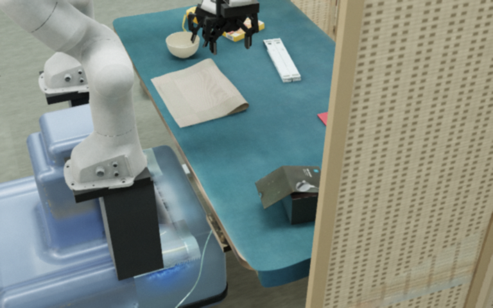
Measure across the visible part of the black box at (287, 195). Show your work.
Real span ≈ 12.9 cm
Edge pixels: (287, 165), (287, 216)
Span in pixels = 216 - 165 = 51 px
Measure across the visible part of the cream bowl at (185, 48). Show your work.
Real span ≈ 10.9 cm
Edge pixels: (166, 44), (198, 44)
Span in pixels = 198 - 166 = 32 px
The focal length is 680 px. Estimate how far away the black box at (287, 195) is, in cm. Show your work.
Depth = focal length · real span / span in pixels = 680 · 12.9 / 51 = 172.0 cm
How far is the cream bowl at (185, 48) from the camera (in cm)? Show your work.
Depth = focal length · real span / span in pixels = 680 · 10.9 / 32 = 231.6 cm
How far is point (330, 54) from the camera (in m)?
2.377
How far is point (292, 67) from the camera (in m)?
2.275
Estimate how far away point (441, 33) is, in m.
1.262
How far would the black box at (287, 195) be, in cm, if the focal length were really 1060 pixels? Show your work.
Depth = focal length · real span / span in pixels = 1060 · 12.9 / 51 = 268.1 cm
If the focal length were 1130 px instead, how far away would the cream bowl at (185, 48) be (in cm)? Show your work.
Depth = focal length · real span / span in pixels = 1130 · 10.9 / 32 = 384.9 cm
